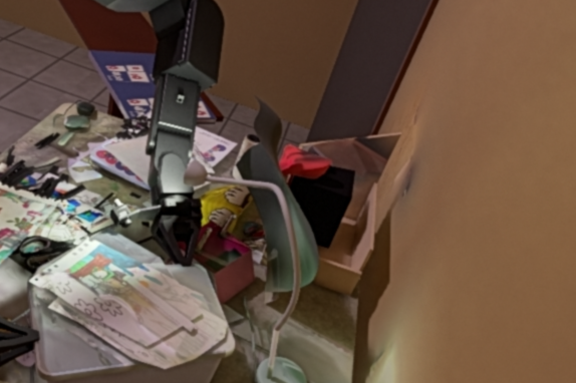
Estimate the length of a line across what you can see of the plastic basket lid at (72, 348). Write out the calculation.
Physical size: about 8.5 cm
Edge pixels: (49, 380), (87, 329)
Size in the image = sqrt((87 - 49)^2 + (380 - 329)^2) = 64 px
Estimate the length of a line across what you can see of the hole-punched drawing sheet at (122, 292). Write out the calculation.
Physical size: about 20.6 cm
Edge pixels: (60, 258), (182, 325)
Size in the image = sqrt((182 - 60)^2 + (325 - 258)^2) = 139 px
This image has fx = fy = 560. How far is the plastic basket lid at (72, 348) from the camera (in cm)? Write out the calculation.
Depth = focal length * physical size / size in the image = 560 * 8.5 / 64 = 74.4 cm
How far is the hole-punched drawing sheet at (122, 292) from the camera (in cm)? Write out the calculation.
Depth = focal length * physical size / size in the image = 560 * 20.6 / 139 = 83.0 cm
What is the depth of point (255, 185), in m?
0.845
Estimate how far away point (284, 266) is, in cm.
102.2
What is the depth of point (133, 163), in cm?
121.4
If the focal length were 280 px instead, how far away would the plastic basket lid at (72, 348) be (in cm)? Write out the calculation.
Depth = focal length * physical size / size in the image = 280 * 8.5 / 64 = 37.2 cm
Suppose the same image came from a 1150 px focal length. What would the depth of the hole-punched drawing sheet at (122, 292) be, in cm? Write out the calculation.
Depth = focal length * physical size / size in the image = 1150 * 20.6 / 139 = 170.4 cm
